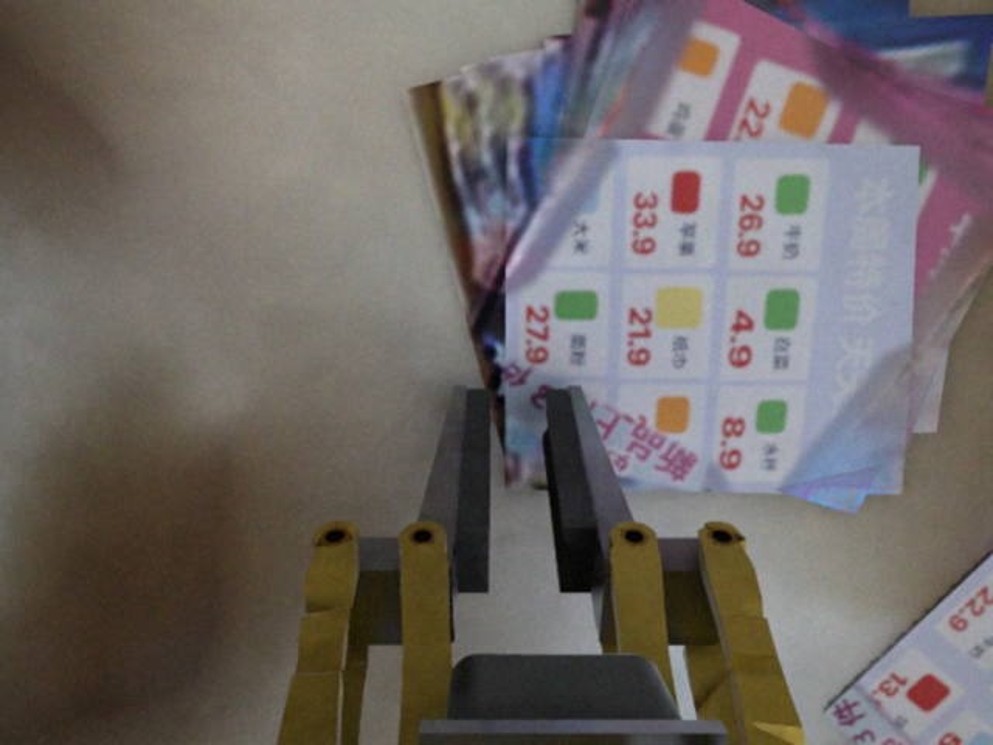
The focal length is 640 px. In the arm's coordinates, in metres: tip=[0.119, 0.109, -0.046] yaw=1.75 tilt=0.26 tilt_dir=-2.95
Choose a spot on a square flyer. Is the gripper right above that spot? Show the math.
Square flyer: at (785, 317)
Going straight down, the gripper lands at: (516, 407)
Gap right in the image ≈ 0.091 m
Gap up in the image ≈ 0.031 m
Image right, in the arm's axes = (cos(yaw), sin(yaw)) = (cos(1.75), sin(1.75)) = (-0.178, 0.984)
Image up, in the arm's axes = (-sin(yaw), cos(yaw)) = (-0.984, -0.178)
Move = gap right * image right + gap up * image up = 0.091 * (-0.178, 0.984) + 0.031 * (-0.984, -0.178) = (-0.047, 0.084) m
Target = tip + move = (0.119, 0.109) + (-0.047, 0.084) = (0.072, 0.193) m
Distance to move = sqrt((-0.047)^2 + 0.084^2) = 0.096 m
Lined up (within 0.02 m)? 0.096 >= 0.02, so no
